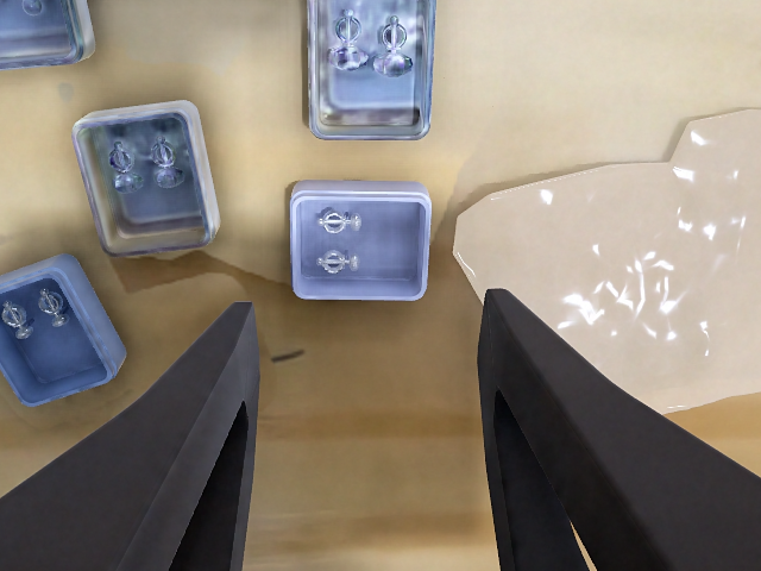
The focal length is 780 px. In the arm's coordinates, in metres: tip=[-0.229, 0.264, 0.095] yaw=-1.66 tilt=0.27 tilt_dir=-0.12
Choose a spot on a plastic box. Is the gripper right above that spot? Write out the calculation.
Plastic box: at (388, 223)
Where the gripper would land: (364, 250)
Offset right in the image ≈ 0.005 m
Offset up in the image ≈ 0.005 m
Image right, in the arm's axes = (cos(yaw), sin(yaw)) = (cos(-1.66), sin(-1.66)) = (-0.089, -0.996)
Image up, in the arm's axes = (-sin(yaw), cos(yaw)) = (0.996, -0.089)
Move = offset right × image right + offset up × image up = 0.005 × (-0.089, -0.996) + 0.005 × (0.996, -0.089) = (0.005, -0.005) m
Target = tip + move = (-0.229, 0.264) + (0.005, -0.005) = (-0.224, 0.259) m
Length of the move = √(0.005² + (-0.005)²) = 0.007 m
Lined up (within 0.02 m)? 0.007 < 0.02, so yes
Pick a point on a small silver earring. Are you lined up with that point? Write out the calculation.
Small silver earring: at (324, 221)
Where the gripper would land: (364, 250)
Offset right in the image ≈ -0.008 m
Offset up in the image ≈ 0.007 m
Image right, in the arm's axes = (cos(yaw), sin(yaw)) = (cos(-1.66), sin(-1.66)) = (-0.089, -0.996)
Image up, in the arm's axes = (-sin(yaw), cos(yaw)) = (0.996, -0.089)
Move = offset right × image right + offset up × image up = -0.008 × (-0.089, -0.996) + 0.007 × (0.996, -0.089) = (0.008, 0.007) m
Target = tip + move = (-0.229, 0.264) + (0.008, 0.007) = (-0.221, 0.271) m
Length of the move = √(0.008² + 0.007²) = 0.011 m
Lined up (within 0.02 m)? 0.011 < 0.02, so yes
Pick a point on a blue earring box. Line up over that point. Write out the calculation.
Blue earring box: at (57, 308)
Where the gripper would land: (364, 250)
Offset right in the image ≈ -0.057 m
Offset up in the image ≈ -0.009 m
Image right, in the arm's axes = (cos(yaw), sin(yaw)) = (cos(-1.66), sin(-1.66)) = (-0.089, -0.996)
Image up, in the arm's axes = (-sin(yaw), cos(yaw)) = (0.996, -0.089)
Move = offset right × image right + offset up × image up = -0.057 × (-0.089, -0.996) + (-0.009) × (0.996, -0.089) = (-0.004, 0.058) m
Target = tip + move = (-0.229, 0.264) + (-0.004, 0.058) = (-0.233, 0.322) m
Length of the move = √((-0.004)² + 0.058²) = 0.058 m
Lined up before moving (within 0.02 m)? 0.058 ≥ 0.02, so no
